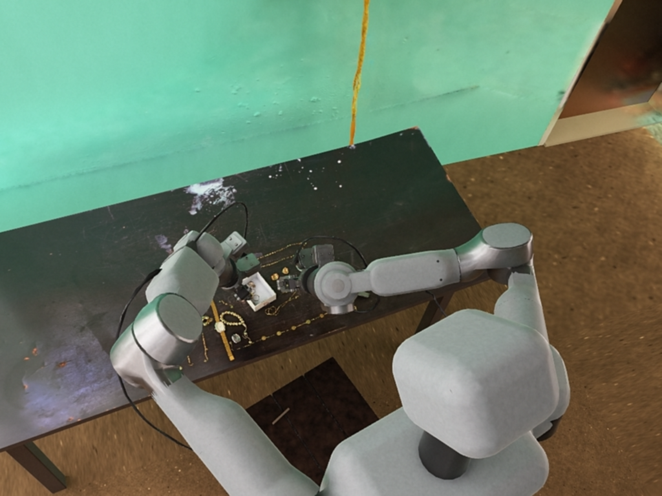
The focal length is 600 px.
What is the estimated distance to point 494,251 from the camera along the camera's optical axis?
1.169 meters

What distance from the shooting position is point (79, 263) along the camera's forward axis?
1536 millimetres

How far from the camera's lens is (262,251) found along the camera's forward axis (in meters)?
1.617

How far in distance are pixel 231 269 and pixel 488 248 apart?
53.8 centimetres

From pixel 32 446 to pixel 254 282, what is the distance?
28.81 inches

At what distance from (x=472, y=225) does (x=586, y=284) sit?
1038 millimetres

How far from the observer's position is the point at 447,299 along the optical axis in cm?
193.9

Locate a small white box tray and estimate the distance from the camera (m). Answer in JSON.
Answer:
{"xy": [263, 286], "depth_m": 1.551}

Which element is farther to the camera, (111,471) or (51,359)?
(111,471)

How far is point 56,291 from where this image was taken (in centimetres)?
148.2

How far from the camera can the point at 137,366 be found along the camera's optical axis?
82.3cm

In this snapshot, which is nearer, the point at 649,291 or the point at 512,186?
the point at 649,291

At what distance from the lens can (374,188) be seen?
5.879 ft

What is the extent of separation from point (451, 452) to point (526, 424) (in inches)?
6.29

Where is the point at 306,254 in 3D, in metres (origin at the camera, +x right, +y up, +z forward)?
(-0.056, -0.016, 1.378)

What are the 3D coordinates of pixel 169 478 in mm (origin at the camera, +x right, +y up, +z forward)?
(-512, -734, 1897)

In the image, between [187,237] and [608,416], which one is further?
[608,416]

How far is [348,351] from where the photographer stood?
7.286 ft
